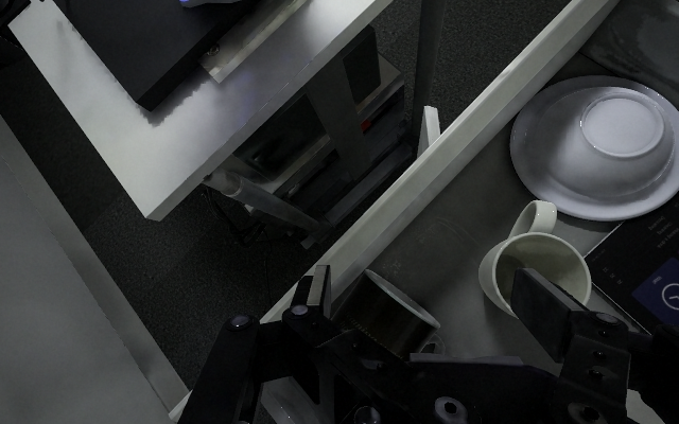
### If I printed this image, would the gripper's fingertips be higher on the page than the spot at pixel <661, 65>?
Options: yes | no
no

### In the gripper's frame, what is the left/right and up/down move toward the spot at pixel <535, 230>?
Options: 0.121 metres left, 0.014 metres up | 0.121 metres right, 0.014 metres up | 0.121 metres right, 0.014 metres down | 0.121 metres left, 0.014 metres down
0.121 metres right, 0.014 metres down

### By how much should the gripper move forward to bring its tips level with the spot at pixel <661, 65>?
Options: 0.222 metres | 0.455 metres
0.222 metres

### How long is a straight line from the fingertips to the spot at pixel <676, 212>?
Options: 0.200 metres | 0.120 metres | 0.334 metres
0.334 metres

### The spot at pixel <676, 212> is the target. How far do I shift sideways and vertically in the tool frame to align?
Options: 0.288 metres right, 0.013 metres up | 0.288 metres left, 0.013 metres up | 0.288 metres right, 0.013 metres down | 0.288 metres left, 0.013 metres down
0.288 metres right, 0.013 metres down

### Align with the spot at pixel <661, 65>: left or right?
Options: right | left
right

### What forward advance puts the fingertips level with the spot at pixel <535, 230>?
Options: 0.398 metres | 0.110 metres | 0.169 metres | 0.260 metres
0.110 metres

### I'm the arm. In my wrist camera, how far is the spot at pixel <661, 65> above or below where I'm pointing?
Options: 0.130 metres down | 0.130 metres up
0.130 metres up

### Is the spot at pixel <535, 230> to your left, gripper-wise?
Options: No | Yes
No

